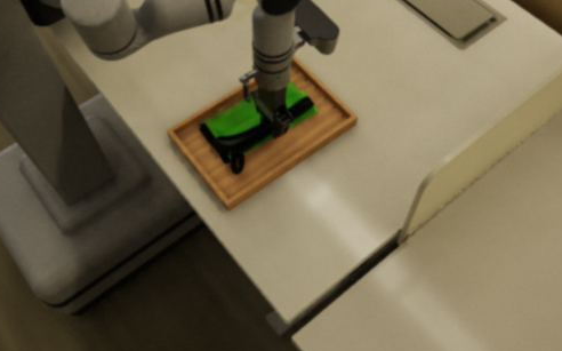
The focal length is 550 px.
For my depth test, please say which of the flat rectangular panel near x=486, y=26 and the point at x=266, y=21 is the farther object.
The flat rectangular panel near x=486, y=26

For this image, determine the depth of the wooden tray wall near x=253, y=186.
Around 92.3 cm

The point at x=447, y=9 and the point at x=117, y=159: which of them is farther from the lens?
The point at x=117, y=159

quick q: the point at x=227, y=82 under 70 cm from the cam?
Nope

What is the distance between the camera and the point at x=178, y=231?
Around 166.8 cm

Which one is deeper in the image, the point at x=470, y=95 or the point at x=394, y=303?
The point at x=470, y=95

